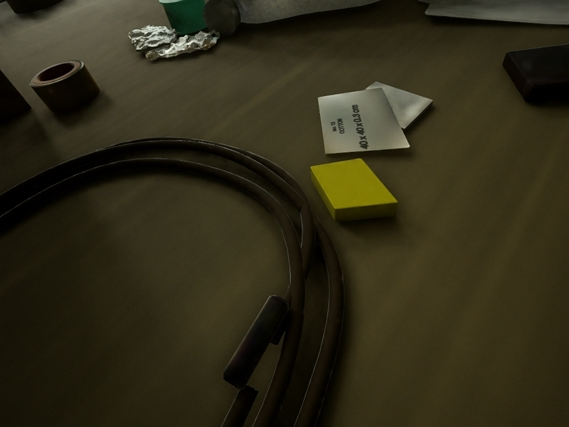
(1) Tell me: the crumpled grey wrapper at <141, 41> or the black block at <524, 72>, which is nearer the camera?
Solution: the black block
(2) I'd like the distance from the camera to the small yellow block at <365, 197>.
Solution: 0.131m
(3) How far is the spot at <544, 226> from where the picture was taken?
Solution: 0.120m
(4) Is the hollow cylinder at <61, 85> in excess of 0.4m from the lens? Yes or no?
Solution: no
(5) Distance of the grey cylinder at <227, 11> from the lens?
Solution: 0.282m
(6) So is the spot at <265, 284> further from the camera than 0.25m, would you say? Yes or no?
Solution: no
